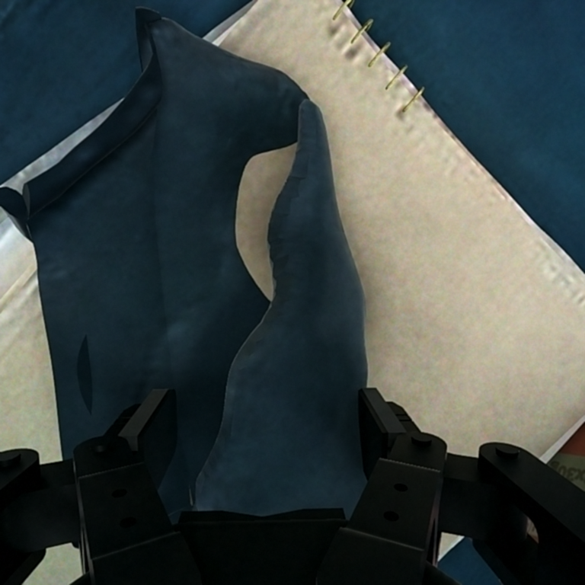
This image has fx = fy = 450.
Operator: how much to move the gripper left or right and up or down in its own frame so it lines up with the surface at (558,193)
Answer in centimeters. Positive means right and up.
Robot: (+12.6, +7.8)
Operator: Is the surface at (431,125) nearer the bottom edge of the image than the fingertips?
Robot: nope
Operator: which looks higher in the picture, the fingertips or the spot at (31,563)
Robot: the fingertips
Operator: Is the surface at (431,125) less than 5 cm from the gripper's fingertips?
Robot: nope
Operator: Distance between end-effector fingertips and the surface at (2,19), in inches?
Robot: 7.1
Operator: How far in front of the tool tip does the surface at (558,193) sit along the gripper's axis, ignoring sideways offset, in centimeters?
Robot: 4.6
